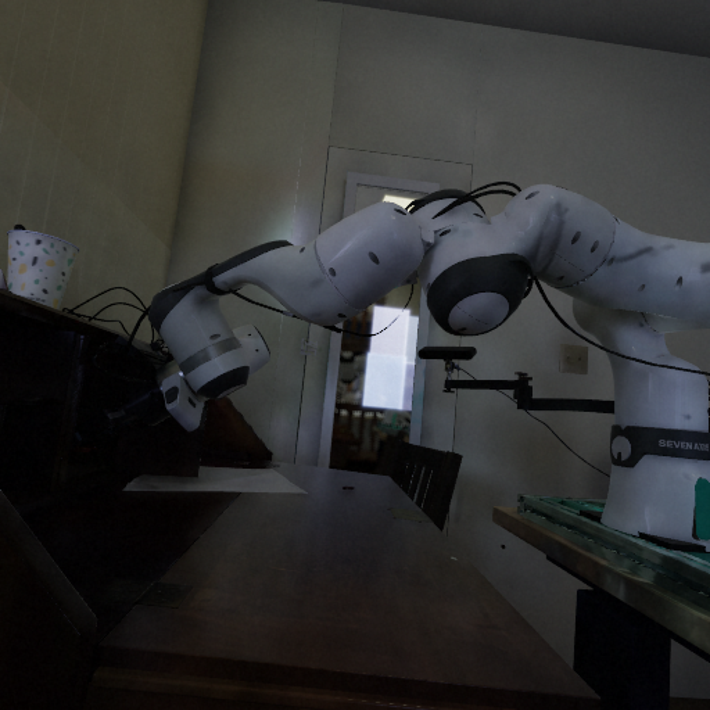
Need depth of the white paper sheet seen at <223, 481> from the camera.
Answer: 84.8 cm
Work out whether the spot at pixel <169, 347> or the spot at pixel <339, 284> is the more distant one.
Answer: the spot at pixel <169, 347>
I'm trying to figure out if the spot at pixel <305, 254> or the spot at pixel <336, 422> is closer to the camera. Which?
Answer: the spot at pixel <305, 254>
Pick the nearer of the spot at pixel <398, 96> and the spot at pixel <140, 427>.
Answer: the spot at pixel <140, 427>
